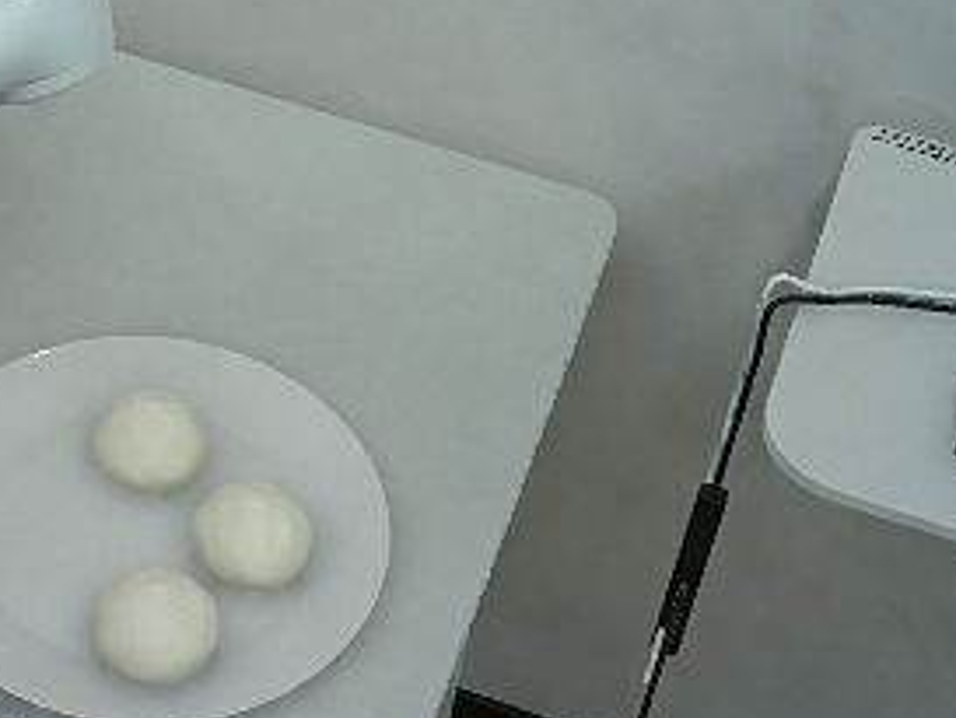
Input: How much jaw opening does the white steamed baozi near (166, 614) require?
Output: 0.07 metres
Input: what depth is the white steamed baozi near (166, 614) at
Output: 1.46 metres
